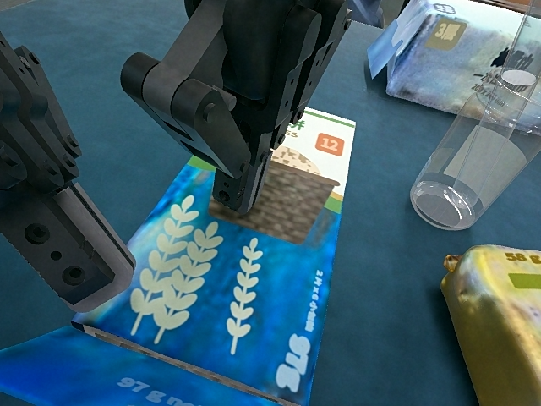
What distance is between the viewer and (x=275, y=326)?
0.484 ft

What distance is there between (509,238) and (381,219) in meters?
0.110

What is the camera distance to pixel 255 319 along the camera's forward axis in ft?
0.485

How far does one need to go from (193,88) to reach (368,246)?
0.659 ft

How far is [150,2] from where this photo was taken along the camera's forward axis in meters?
0.512

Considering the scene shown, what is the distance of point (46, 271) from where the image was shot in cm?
10.3

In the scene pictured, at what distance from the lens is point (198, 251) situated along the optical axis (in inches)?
6.56

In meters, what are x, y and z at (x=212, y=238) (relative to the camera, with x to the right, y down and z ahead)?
(-0.029, 0.018, 0.173)

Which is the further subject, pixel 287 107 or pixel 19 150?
pixel 287 107

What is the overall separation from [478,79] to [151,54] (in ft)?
1.216

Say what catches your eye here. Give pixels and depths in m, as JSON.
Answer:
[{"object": "clear jar", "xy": [478, 134], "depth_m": 0.223}]

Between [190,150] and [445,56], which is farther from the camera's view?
[445,56]

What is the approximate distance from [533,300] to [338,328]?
4.06 inches

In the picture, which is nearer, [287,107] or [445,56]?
[287,107]

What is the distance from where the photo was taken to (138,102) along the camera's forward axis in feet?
0.326

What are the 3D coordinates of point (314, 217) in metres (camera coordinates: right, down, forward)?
(0.025, 0.008, 0.195)

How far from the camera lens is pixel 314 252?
0.178 metres

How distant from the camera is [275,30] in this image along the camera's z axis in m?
0.105
